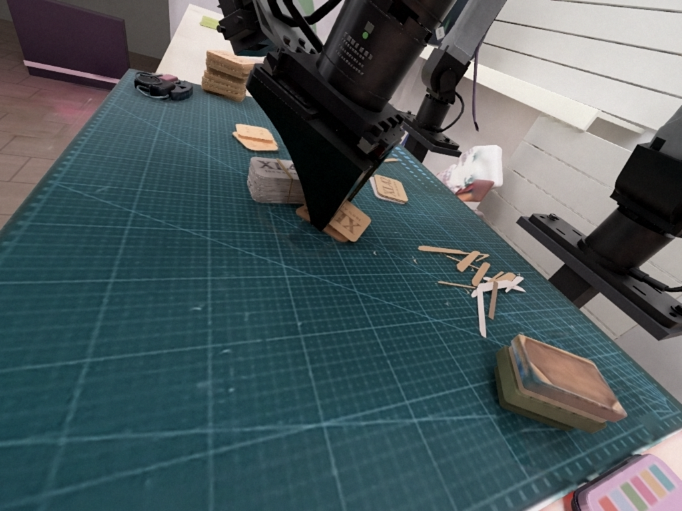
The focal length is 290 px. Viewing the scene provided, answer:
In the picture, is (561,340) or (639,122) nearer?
(561,340)

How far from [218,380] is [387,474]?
91mm

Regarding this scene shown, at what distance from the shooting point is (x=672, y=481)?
16.3 cm

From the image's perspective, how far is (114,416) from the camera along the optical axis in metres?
0.121

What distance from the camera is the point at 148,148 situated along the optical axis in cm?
28.5

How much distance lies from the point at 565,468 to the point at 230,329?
201mm

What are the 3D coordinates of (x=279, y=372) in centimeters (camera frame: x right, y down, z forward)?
(-3.3, 6.2, 15.5)

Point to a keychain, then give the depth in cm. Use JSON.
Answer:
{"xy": [160, 86], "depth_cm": 38.0}

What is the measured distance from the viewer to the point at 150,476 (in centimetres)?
11.0

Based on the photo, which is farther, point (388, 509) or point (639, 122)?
point (639, 122)

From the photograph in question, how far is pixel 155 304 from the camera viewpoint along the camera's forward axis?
0.537 ft

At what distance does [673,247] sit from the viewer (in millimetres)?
880

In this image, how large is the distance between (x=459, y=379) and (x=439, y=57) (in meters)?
0.631

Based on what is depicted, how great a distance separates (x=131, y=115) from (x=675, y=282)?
4.497ft

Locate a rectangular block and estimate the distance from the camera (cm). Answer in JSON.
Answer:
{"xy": [537, 372], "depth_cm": 16.1}

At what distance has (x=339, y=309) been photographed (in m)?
0.201

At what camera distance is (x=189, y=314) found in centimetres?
16.5

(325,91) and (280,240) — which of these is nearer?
(325,91)

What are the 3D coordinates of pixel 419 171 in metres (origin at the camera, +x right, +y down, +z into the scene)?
(0.128, -0.136, 0.477)
